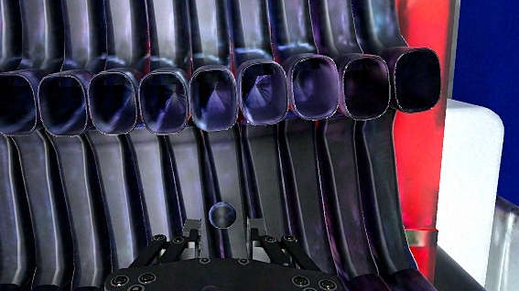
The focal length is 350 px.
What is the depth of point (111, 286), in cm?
12.9
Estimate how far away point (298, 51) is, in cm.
19.6
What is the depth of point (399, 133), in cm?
23.5
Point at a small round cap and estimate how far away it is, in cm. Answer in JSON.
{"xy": [217, 213], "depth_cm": 22.0}
